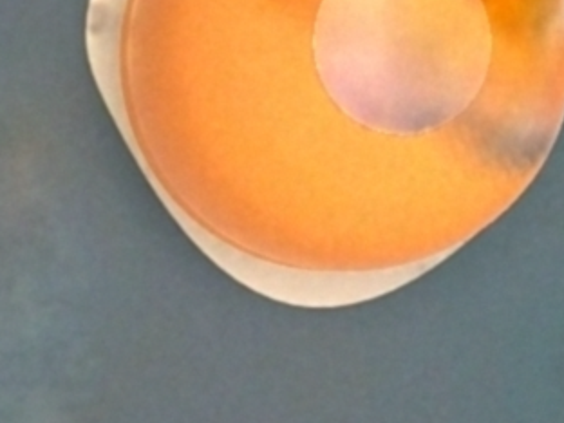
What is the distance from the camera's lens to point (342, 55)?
0.389 ft

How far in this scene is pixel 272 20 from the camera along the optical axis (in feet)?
0.392

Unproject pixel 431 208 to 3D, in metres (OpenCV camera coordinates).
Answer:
(0.019, 0.000, 0.128)

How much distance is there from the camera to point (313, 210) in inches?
5.01

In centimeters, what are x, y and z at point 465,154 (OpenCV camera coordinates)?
(2.3, -0.7, 12.4)

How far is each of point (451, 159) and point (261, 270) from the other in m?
0.058

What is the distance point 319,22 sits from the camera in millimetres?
118

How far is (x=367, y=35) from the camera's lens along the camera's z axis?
11.9 cm

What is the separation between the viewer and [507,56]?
0.122 metres

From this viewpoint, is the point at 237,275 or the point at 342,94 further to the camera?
the point at 237,275

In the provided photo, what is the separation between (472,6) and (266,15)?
0.083 feet

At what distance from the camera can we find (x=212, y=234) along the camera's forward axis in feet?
0.542

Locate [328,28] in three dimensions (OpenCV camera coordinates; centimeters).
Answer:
(0.6, -2.2, 11.8)

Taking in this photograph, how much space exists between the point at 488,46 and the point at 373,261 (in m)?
0.035

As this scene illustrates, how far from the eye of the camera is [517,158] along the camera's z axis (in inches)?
5.10

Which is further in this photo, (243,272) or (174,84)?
(243,272)

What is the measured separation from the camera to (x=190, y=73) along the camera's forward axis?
0.126 m

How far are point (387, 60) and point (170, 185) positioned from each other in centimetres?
5.2

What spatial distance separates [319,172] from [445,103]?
18 millimetres

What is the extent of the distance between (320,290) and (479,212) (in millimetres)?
49
